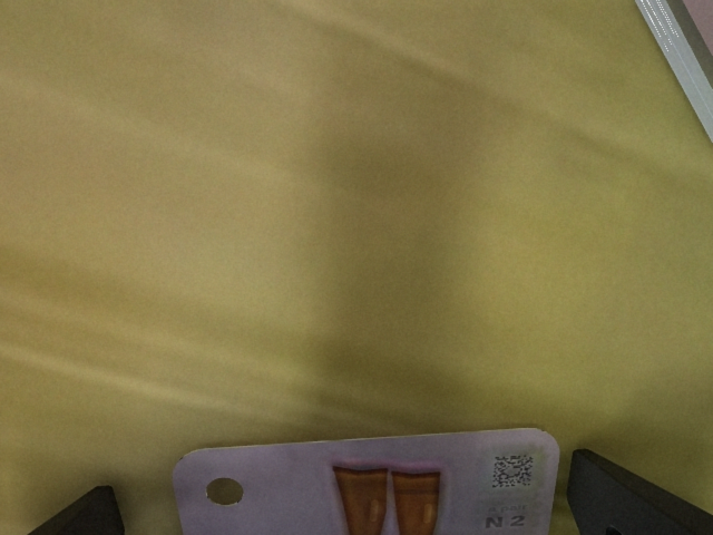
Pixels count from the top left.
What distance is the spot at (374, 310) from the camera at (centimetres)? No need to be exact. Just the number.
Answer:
9
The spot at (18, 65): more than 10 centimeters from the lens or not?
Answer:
No.
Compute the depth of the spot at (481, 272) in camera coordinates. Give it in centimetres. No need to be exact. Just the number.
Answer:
9
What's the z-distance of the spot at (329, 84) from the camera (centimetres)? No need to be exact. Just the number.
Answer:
7
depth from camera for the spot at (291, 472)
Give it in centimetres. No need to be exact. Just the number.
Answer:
10
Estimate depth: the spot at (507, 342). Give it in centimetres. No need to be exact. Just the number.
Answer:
9
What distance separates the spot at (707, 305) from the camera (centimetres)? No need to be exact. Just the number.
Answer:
9
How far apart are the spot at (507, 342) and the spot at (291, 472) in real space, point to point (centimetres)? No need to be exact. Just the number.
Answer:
5
